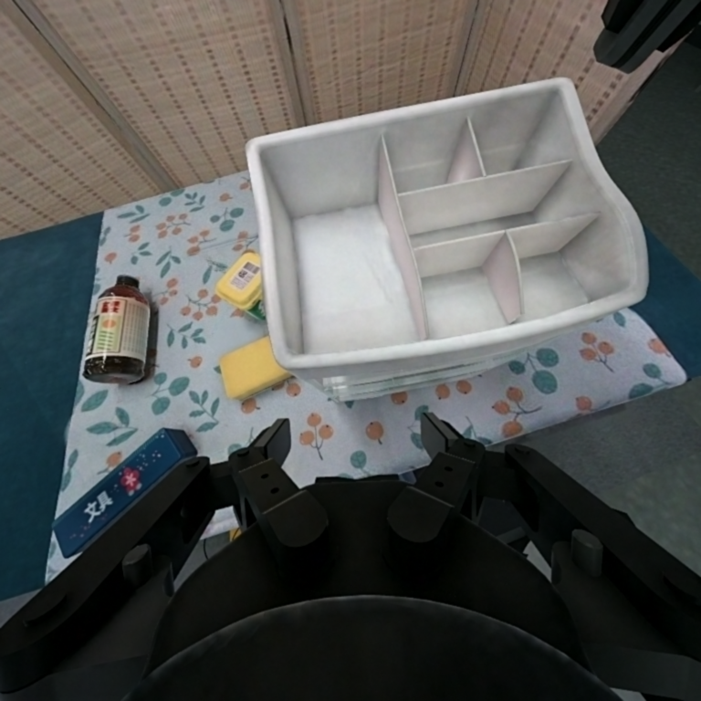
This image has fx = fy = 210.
Euclidean distance the brown bottle at [117, 340] to the white drawer organizer at [529, 233] (centimeters)	51
depth of the spot at pixel [41, 466] (centimeters)	33
range to the brown bottle at [117, 340] (centimeters)	33
est. distance the spot at pixel [410, 5] to the spot at pixel [600, 214] (centimeters)	84
the white drawer organizer at [529, 233] z distance from camera (centimeters)	13
the spot at pixel [603, 183] distance from viewpoint (centimeters)	13
the spot at pixel [298, 227] depth value (centimeters)	19
